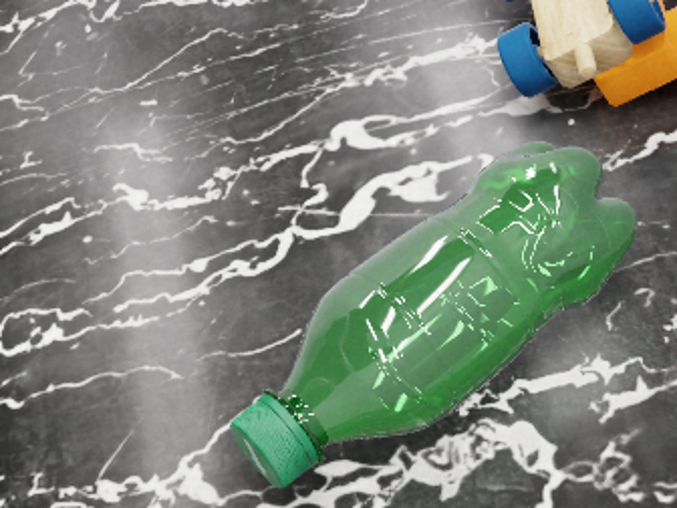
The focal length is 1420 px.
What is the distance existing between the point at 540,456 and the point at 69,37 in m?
0.360

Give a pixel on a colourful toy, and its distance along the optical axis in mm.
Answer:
(593, 7), 592 mm

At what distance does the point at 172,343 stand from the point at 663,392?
0.194 meters

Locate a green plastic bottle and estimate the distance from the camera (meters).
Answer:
[476, 299], 0.492 meters

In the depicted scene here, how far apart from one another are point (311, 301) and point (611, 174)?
130 millimetres

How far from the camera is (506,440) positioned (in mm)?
515

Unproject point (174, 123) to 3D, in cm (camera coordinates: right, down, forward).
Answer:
(-7.8, -6.2, 66.9)

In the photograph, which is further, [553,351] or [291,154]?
[291,154]

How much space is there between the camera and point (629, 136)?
0.599 metres

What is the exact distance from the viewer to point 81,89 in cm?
70.3

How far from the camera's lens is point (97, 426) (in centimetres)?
55.9

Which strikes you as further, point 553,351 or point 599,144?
point 599,144

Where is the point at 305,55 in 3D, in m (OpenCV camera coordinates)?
(-0.016, -0.094, 0.680)

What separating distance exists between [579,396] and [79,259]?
23.1 centimetres

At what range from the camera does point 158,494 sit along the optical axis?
53.1cm

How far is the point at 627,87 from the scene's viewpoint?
60.1 cm

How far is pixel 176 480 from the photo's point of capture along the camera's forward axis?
533 mm

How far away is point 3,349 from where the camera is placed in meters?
0.598
